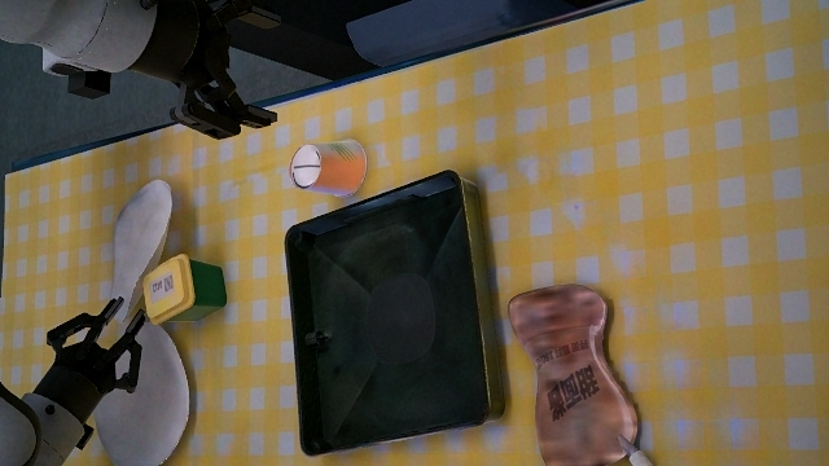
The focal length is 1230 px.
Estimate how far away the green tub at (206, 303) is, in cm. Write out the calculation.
Physical size ≈ 8.3 cm
Edge pixels: (190, 322), (214, 265)
Apparent size = √((214 − 190)² + (322 − 265)²) = 62 px
Depth = focal length × physical size ÷ apparent size = 1230 × 8.3 ÷ 62 = 164.7 cm
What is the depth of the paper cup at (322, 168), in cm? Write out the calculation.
Physical size ≈ 9.3 cm
Edge pixels: (289, 168), (367, 168)
Apparent size = 367 − 289 = 78 px
Depth = focal length × physical size ÷ apparent size = 1230 × 9.3 ÷ 78 = 146.7 cm
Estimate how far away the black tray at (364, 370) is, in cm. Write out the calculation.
Physical size ≈ 27.5 cm
Edge pixels: (374, 197), (404, 439)
Apparent size = √((404 − 374)² + (439 − 197)²) = 244 px
Depth = focal length × physical size ÷ apparent size = 1230 × 27.5 ÷ 244 = 138.6 cm
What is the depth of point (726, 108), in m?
1.155
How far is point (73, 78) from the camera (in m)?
1.036
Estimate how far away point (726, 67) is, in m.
1.160
